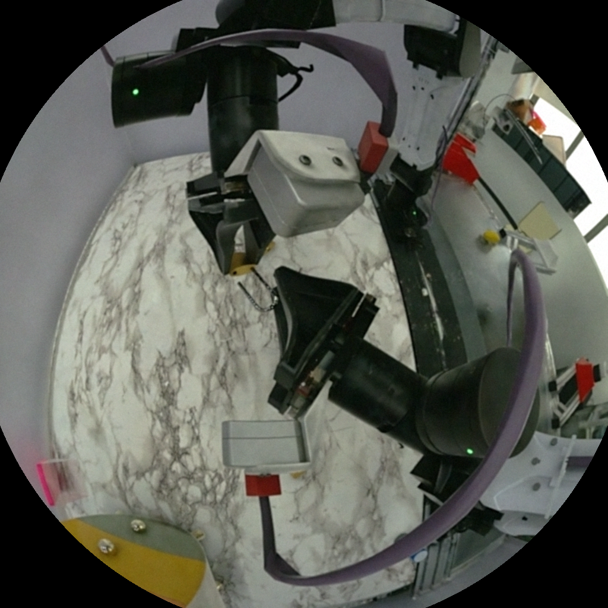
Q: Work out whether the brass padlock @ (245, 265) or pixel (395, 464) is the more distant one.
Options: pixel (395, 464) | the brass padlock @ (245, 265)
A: pixel (395, 464)
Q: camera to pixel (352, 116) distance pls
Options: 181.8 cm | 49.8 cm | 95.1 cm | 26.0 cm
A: 49.8 cm
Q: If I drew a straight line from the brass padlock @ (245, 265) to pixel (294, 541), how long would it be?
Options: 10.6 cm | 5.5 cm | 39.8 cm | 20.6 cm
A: 39.8 cm
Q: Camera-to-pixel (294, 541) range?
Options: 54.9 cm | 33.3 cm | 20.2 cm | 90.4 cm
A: 20.2 cm
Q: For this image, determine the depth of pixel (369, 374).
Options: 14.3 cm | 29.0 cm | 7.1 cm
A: 14.3 cm
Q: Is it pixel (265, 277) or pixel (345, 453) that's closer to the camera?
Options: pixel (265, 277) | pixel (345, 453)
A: pixel (345, 453)
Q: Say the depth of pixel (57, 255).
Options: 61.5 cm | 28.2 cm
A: 28.2 cm
